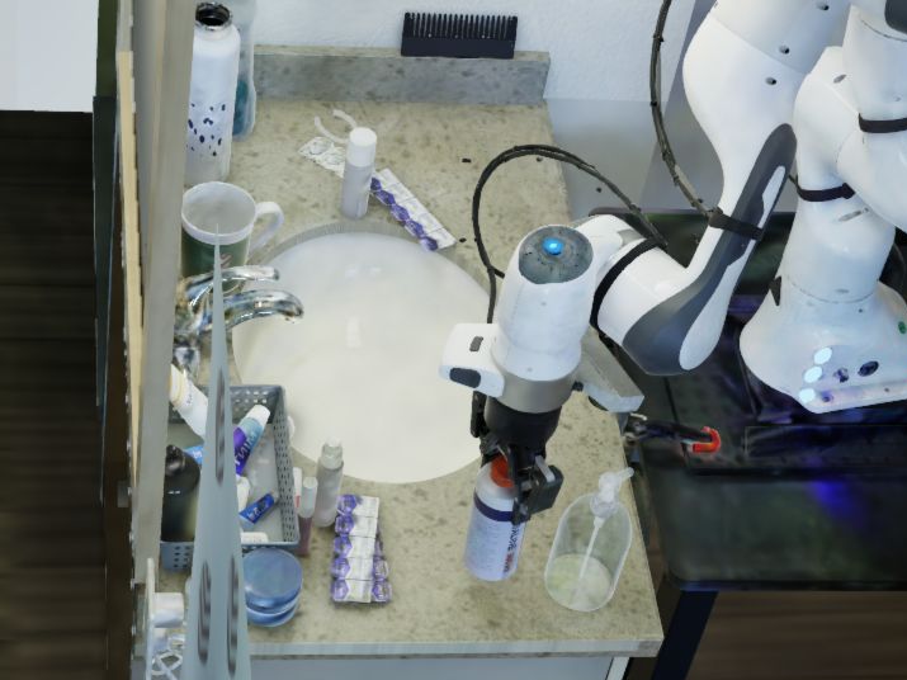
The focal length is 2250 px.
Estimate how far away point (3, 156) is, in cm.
404.9
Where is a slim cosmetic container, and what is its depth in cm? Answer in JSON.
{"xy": [307, 497], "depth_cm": 235.8}
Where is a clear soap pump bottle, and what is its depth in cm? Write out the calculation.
Location: (590, 551)
Opposite edges: (553, 541), (622, 564)
Span in the image = √((622 − 553)² + (564 − 541)²) = 73 px
Real span ≈ 7.8 cm
Distance = focal length × real span ÷ span in the image = 2250 × 7.8 ÷ 73 = 240.4 cm
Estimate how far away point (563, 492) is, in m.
2.53
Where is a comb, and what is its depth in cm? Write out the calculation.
Location: (414, 42)
Opposite edges: (402, 33), (516, 37)
Span in the image = √((516 − 402)² + (37 − 33)²) = 114 px
Real span ≈ 14.8 cm
Distance = focal length × real span ÷ span in the image = 2250 × 14.8 ÷ 114 = 292.1 cm
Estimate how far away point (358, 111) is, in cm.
293.4
